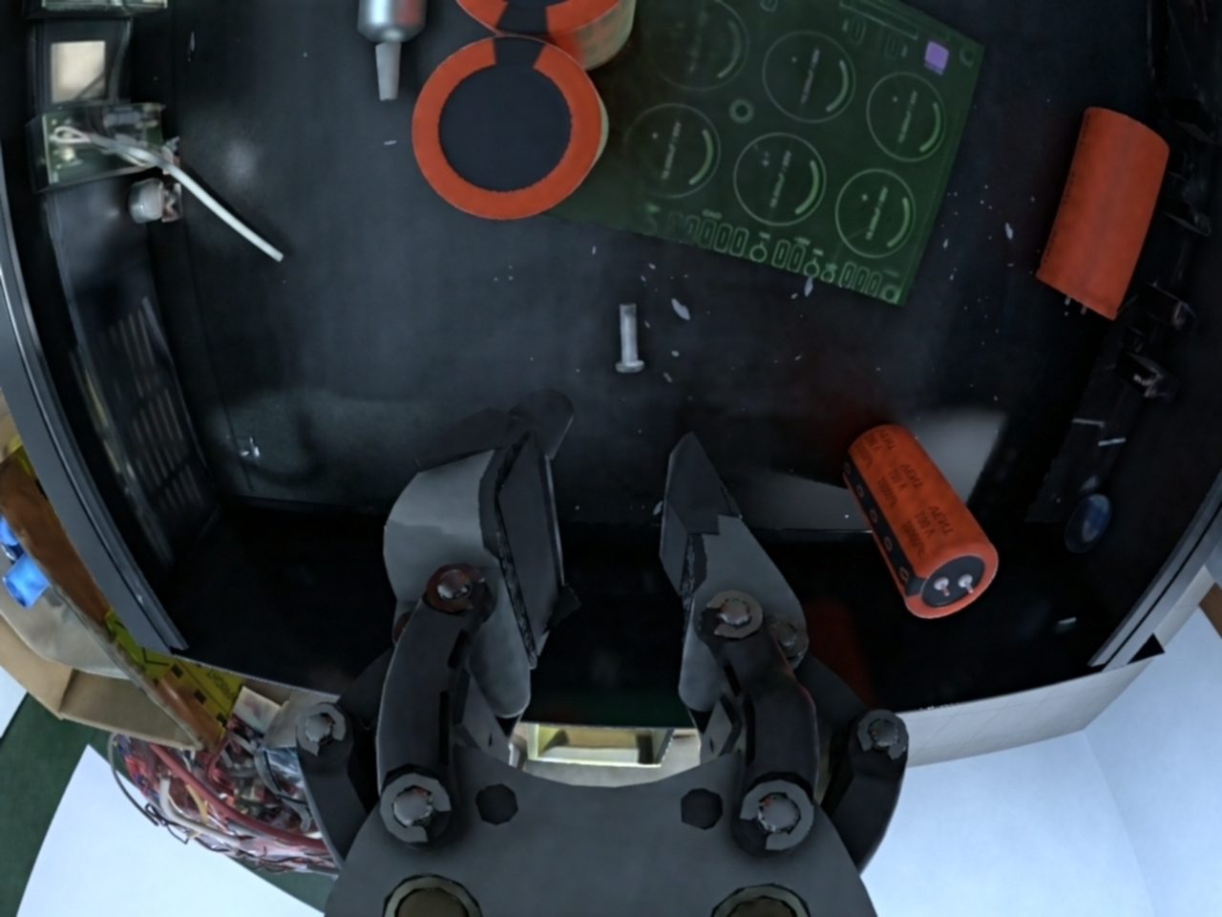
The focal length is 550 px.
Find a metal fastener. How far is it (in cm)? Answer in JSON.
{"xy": [630, 318], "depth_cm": 17.6}
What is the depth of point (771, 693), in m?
0.065
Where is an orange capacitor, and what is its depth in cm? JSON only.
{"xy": [918, 539], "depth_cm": 15.5}
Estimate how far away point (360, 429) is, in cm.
20.6
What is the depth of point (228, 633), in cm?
17.7
